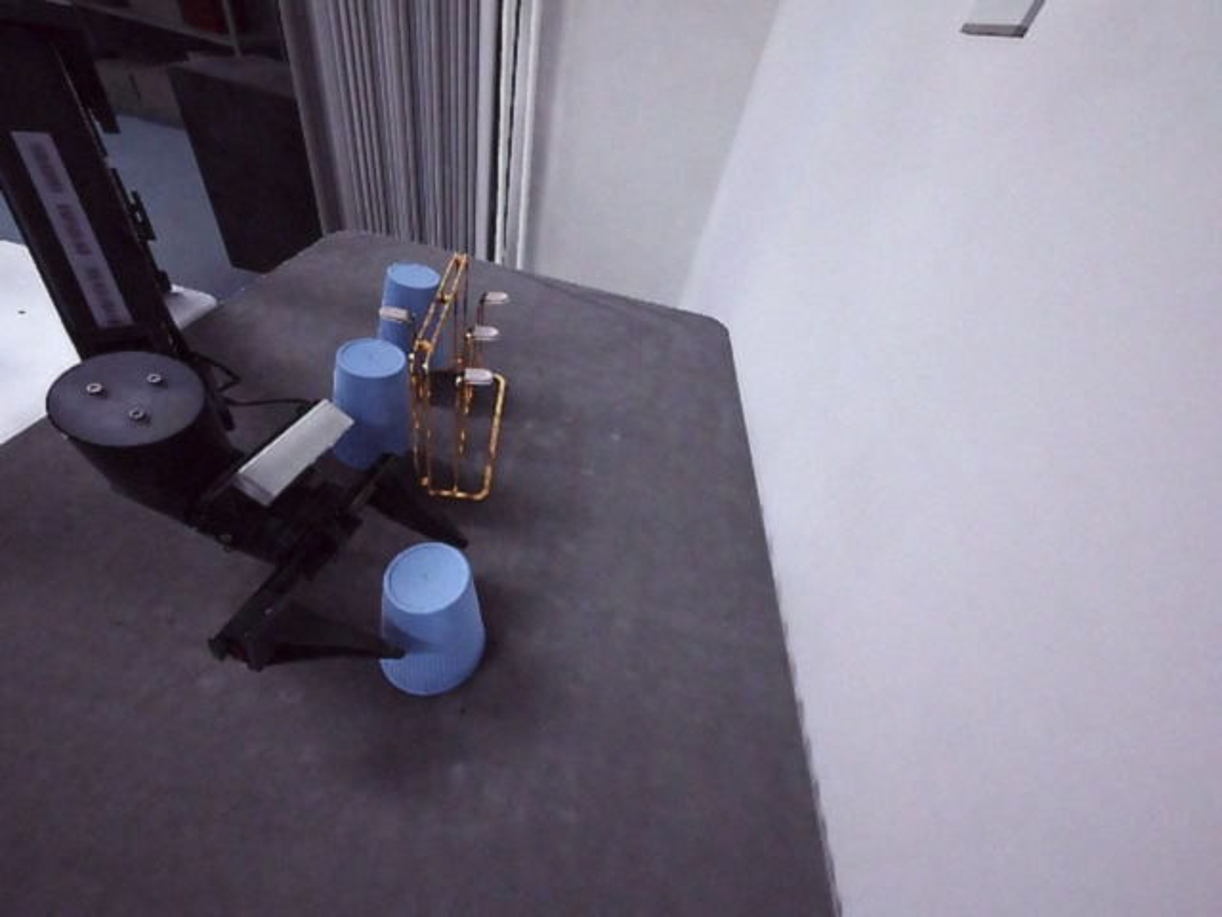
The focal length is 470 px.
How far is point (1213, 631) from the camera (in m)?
0.19
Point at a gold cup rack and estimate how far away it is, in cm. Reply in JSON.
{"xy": [400, 318], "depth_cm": 48.4}
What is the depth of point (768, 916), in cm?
32.4
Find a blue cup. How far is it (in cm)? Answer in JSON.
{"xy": [413, 589], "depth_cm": 32.4}
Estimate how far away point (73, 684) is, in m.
0.33
